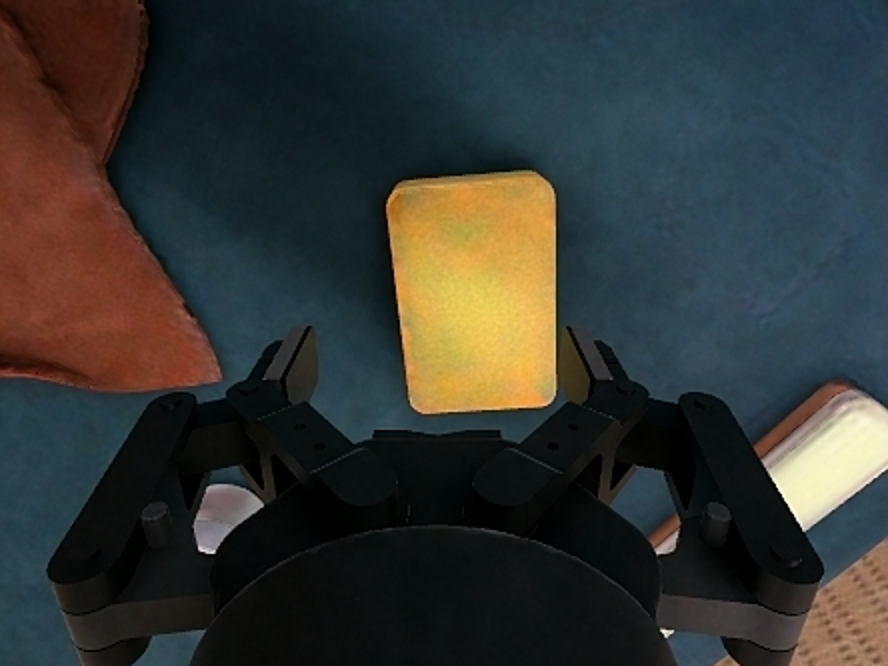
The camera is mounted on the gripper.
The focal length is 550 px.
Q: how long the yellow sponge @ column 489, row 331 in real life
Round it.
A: It's about 0.11m long.
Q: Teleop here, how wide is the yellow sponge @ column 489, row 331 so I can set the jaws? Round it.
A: Roughly 0.07m.
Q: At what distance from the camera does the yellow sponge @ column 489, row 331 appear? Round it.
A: Somewhere near 0.25m.
